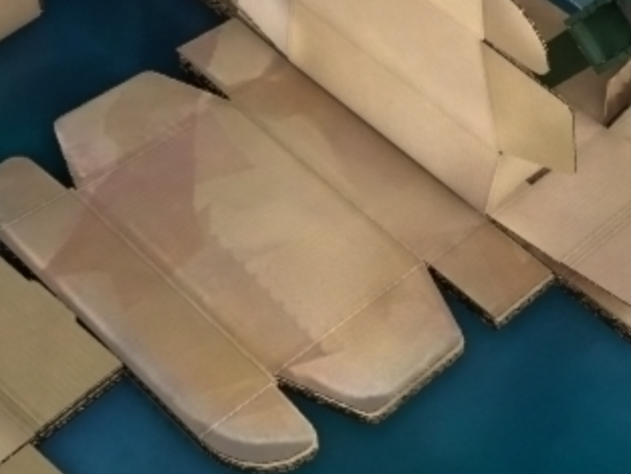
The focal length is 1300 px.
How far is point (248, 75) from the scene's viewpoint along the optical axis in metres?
0.820

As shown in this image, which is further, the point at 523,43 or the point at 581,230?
the point at 581,230

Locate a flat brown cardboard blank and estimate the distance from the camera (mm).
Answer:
(200, 214), 747 mm

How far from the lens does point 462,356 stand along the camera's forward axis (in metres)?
0.711

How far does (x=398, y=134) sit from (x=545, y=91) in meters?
0.174

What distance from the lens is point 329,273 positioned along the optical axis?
2.380ft

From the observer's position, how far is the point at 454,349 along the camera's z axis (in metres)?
0.700

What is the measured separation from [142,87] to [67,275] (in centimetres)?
14.8

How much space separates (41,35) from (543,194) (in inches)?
13.29

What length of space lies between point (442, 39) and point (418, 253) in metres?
0.137

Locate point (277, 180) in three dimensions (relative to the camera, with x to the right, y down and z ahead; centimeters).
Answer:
(-2.2, -3.3, 76.6)

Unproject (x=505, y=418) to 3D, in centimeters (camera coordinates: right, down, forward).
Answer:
(10.0, 9.6, 68.7)

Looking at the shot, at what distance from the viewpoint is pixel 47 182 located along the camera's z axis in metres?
0.755

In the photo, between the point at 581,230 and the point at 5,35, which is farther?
the point at 5,35

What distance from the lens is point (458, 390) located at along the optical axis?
0.697 metres

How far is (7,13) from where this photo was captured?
83.4cm

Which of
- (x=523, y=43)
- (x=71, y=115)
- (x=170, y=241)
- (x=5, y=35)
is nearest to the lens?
(x=523, y=43)

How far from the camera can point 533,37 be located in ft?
1.883
